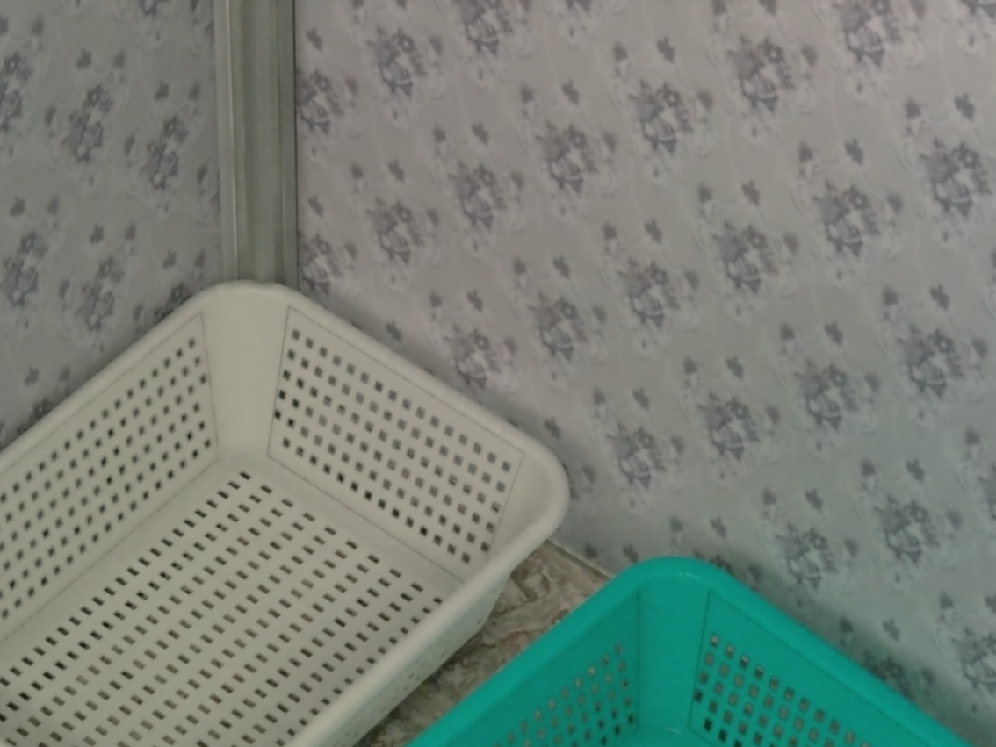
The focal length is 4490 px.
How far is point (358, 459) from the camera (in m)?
2.549
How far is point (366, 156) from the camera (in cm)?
247.9
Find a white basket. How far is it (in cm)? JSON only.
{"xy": [235, 405], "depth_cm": 258.1}
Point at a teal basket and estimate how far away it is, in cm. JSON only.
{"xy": [706, 599], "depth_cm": 241.2}
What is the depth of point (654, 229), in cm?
234.7
